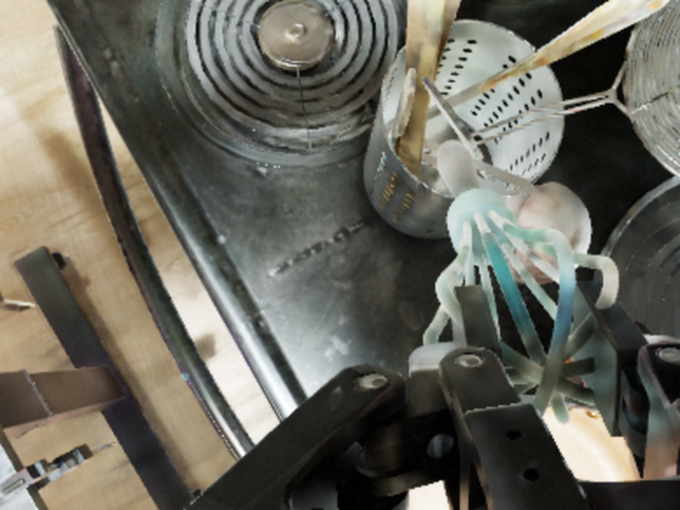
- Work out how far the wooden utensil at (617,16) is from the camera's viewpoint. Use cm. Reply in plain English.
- The distance between the lens and the wooden utensil at (617,16) is 35.6 cm.
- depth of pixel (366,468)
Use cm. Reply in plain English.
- Relative to the camera, pixel (366,468) sits at a depth of 12.4 cm.
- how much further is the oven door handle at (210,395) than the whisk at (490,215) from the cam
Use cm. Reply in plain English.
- From the camera, the oven door handle at (210,395) is more distant than the whisk at (490,215) by 41.0 cm.
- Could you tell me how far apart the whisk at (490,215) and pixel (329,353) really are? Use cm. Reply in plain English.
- Measured in 3D, the distance from the whisk at (490,215) to pixel (329,353) is 36.7 cm.
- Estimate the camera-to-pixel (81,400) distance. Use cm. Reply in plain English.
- Measured from the camera, pixel (81,400) is 116.7 cm away.
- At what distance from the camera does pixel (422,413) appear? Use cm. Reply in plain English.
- Pixel (422,413) is at a depth of 11.9 cm.
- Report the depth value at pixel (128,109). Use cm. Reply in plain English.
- The depth of pixel (128,109) is 59.8 cm.
